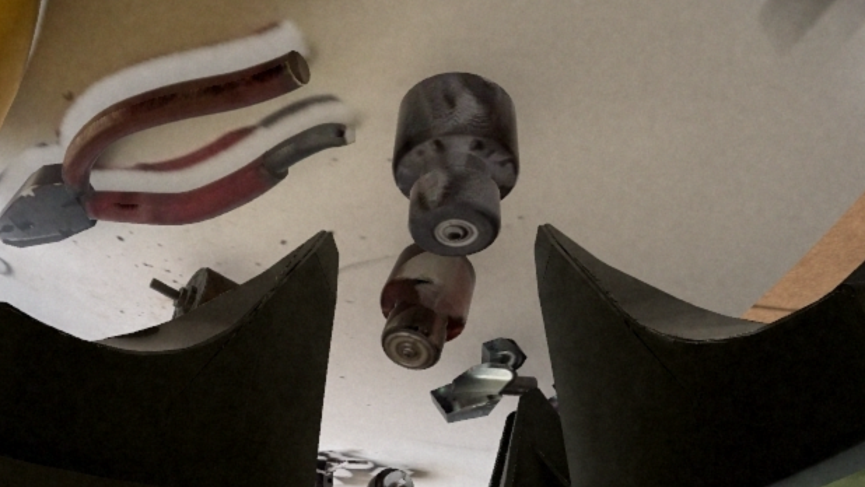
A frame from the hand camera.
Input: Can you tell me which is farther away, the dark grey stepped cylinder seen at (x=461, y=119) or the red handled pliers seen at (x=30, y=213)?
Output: The red handled pliers.
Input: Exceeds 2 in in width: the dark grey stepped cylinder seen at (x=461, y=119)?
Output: No.
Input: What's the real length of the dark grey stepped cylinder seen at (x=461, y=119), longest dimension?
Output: 2.1 in.
